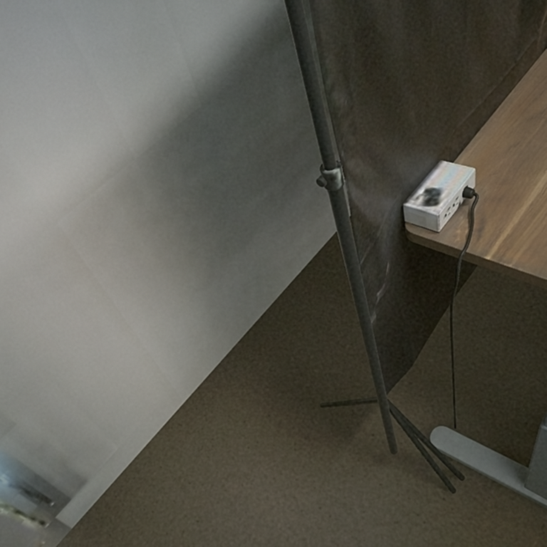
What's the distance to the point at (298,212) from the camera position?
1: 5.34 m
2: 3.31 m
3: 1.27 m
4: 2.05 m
4
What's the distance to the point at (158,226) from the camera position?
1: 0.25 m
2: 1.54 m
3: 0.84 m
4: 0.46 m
2
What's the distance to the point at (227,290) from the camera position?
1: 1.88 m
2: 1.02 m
1
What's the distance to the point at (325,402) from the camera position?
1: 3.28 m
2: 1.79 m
2
